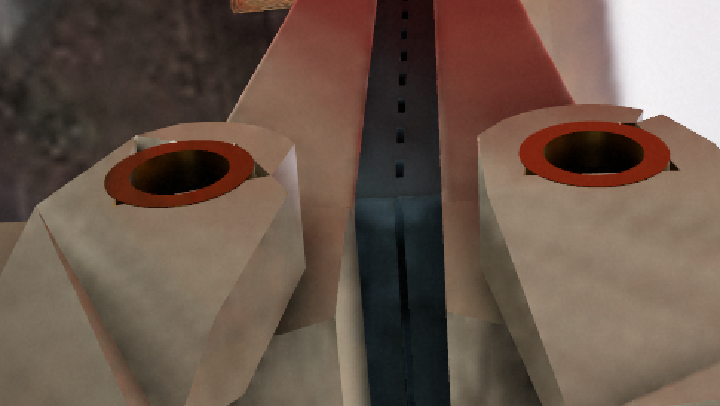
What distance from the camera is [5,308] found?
0.125 feet

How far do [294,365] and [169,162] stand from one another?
0.40 inches

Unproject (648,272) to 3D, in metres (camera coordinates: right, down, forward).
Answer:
(0.010, 0.002, 0.036)

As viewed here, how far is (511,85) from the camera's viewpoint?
0.063 m

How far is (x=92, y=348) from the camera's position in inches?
1.34

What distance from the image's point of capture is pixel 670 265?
0.036 metres

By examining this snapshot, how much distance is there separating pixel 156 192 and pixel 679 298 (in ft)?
0.074

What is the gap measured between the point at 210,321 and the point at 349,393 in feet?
0.046

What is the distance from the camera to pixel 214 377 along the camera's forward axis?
35 mm

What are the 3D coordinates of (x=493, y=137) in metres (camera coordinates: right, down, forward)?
(0.006, -0.003, 0.045)

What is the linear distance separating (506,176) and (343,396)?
1.1cm

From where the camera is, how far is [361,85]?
0.065m

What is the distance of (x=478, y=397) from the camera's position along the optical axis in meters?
0.043

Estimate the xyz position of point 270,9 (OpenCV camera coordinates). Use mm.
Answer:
(-37, -81, 455)

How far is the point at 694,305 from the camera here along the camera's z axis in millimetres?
34

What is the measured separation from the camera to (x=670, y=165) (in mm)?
42
